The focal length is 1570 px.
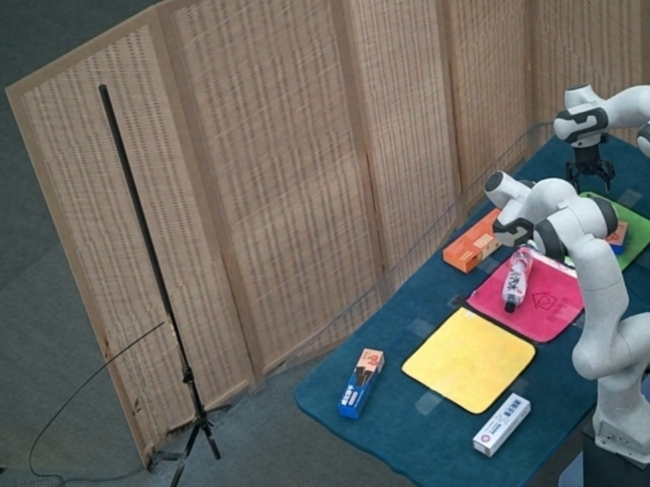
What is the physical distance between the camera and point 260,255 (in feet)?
16.414

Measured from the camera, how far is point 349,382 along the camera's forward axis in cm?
441.6

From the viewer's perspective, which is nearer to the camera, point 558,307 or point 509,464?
point 509,464

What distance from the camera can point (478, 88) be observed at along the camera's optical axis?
5.497 m

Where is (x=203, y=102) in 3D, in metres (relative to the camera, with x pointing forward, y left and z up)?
(4.492, 0.348, 0.406)

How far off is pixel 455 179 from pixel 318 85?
1.153 meters

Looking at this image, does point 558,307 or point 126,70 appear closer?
point 126,70

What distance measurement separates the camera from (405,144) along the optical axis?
5154 mm

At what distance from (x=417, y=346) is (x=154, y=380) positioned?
98.0 cm

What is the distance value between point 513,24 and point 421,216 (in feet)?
2.455

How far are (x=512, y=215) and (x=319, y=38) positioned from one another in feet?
2.530

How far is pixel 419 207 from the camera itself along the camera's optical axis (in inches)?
213.55

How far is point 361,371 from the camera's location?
14.555 feet

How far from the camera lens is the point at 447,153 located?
18.090 feet

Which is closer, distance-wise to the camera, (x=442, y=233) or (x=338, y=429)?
(x=338, y=429)

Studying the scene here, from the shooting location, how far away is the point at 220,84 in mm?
4476

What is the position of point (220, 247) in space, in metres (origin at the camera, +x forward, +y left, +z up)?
(4.899, 0.326, -0.011)
